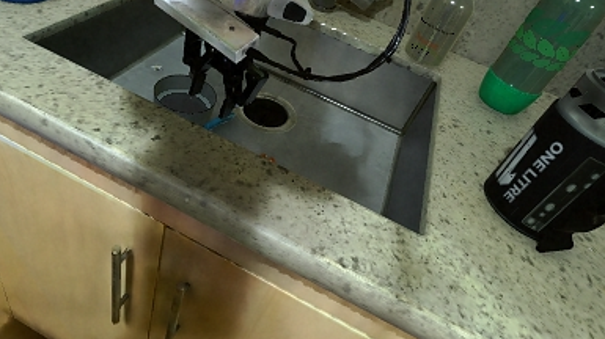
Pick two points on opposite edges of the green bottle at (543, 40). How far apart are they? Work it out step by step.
Physical size ≈ 8.4 cm
Endpoints: (523, 23), (568, 61)
Size in the image = √((568 - 523)² + (61 - 23)²) = 59 px
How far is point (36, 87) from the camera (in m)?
0.430
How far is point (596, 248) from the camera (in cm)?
46.9
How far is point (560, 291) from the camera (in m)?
0.405
